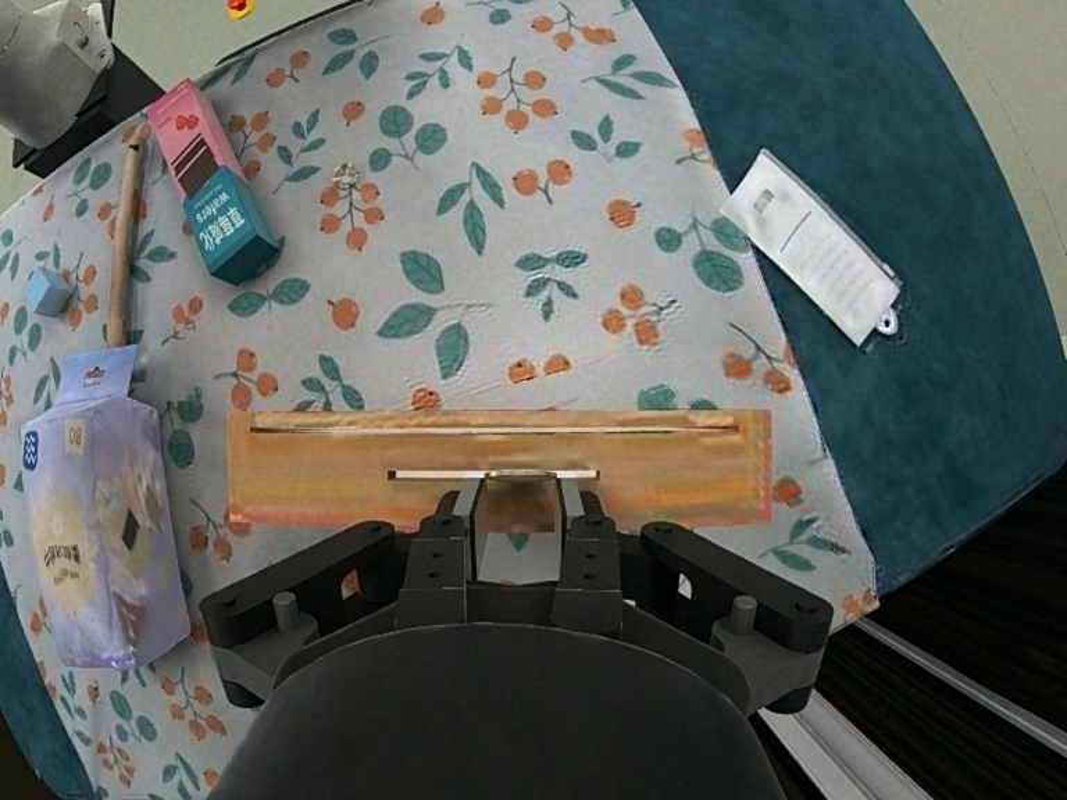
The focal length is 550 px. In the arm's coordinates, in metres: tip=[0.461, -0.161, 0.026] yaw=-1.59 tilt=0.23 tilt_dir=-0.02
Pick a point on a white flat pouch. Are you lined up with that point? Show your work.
White flat pouch: at (842, 263)
Going straight down, the gripper lands at: (521, 504)
Offset right in the image ~ 0.274 m
Offset up in the image ~ 0.166 m
Image right, in the arm's axes = (cos(yaw), sin(yaw)) = (cos(-1.59), sin(-1.59)) = (-0.019, -1.000)
Image up, in the arm's axes = (-sin(yaw), cos(yaw)) = (1.000, -0.019)
Move = offset right * image right + offset up * image up = 0.274 * (-0.019, -1.000) + 0.166 * (1.000, -0.019) = (0.161, -0.277) m
Target = tip + move = (0.461, -0.161) + (0.161, -0.277) = (0.622, -0.438) m
Distance to move = sqrt(0.161**2 + (-0.277)**2) = 0.320 m
Lined up (within 0.02 m)? 0.320 >= 0.02, so no
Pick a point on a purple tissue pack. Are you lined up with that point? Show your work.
Purple tissue pack: at (122, 578)
Going straight down, the gripper lands at: (521, 504)
Offset right in the image ~ -0.313 m
Offset up in the image ~ -0.096 m
Image right, in the arm's axes = (cos(yaw), sin(yaw)) = (cos(-1.59), sin(-1.59)) = (-0.019, -1.000)
Image up, in the arm's axes = (-sin(yaw), cos(yaw)) = (1.000, -0.019)
Move = offset right * image right + offset up * image up = -0.313 * (-0.019, -1.000) + (-0.096) * (1.000, -0.019) = (-0.090, 0.315) m
Target = tip + move = (0.461, -0.161) + (-0.090, 0.315) = (0.371, 0.154) m
Distance to move = sqrt((-0.090)**2 + 0.315**2) = 0.328 m
Lined up (within 0.02 m)? 0.328 >= 0.02, so no
